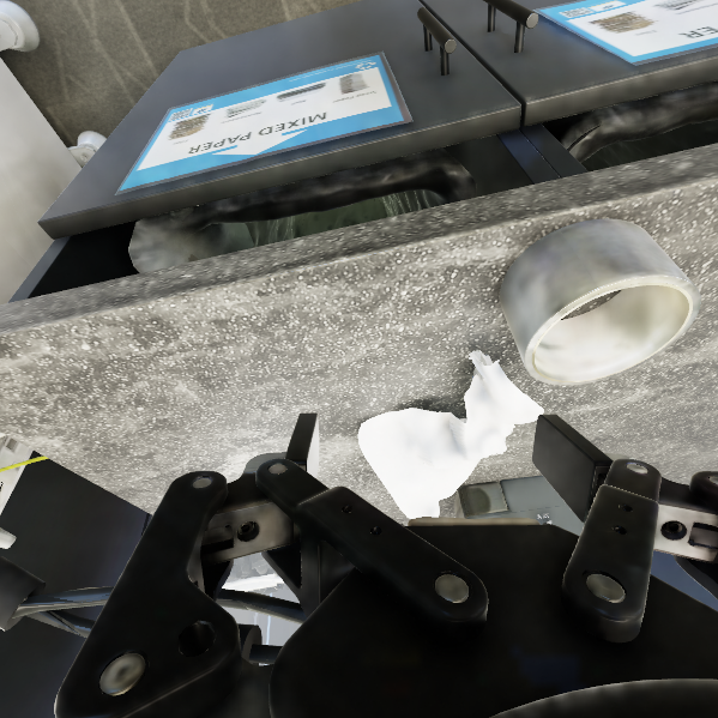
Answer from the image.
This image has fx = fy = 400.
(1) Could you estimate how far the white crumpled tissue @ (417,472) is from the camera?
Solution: Roughly 13.8 in from the viewpoint.
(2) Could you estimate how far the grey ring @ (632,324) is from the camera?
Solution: Roughly 9.6 in from the viewpoint.
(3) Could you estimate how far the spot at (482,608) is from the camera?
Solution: Roughly 2.5 in from the viewpoint.
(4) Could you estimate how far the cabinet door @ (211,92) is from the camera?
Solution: Roughly 21.4 in from the viewpoint.
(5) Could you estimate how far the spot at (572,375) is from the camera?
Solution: Roughly 9.6 in from the viewpoint.
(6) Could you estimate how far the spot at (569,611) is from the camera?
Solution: Roughly 2.6 in from the viewpoint.
